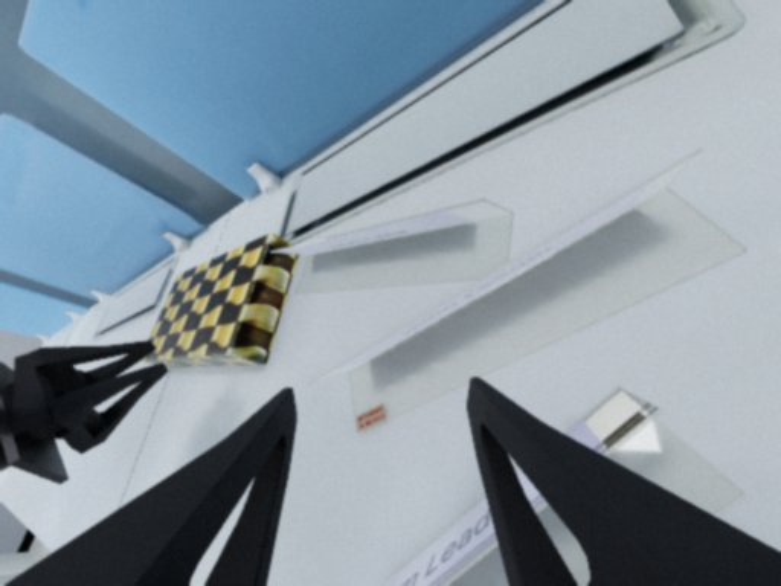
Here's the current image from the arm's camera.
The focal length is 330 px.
1. Which one's closer to my fingers, the clear name plate at 481,231 or the point at 420,16?
clear name plate at 481,231
2. Looking at the wrist feed, should the fingers be moved up or down to point at the point at 330,116?
up
3. How far must the end effector move forward until its tips are level with the point at 330,116? (in cm)
43.0
4. For alignment with the point at 330,116, would you move the gripper left or right?
left
5. Which way is the point at 223,327, left or right of the gripper jaws?
left
